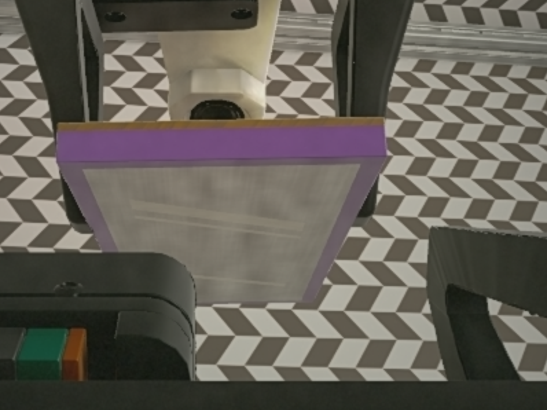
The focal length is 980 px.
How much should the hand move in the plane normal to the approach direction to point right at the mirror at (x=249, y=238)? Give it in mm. The in-plane displacement from the gripper axis to the mirror at (x=249, y=238) amounts to 17 millimetres to the right and 31 millimetres down.
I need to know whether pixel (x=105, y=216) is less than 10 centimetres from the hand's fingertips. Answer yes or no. Yes.
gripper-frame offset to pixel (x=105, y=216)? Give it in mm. Using the gripper's own axes, the move from the fingertips to pixel (x=105, y=216) is 21 millimetres to the left, 16 millimetres down and 63 millimetres forward.
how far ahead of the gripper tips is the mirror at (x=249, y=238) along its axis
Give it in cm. Only counting the approach direction, the mirror at (x=249, y=238) is forward of the fingertip plane by 8.4 centimetres.
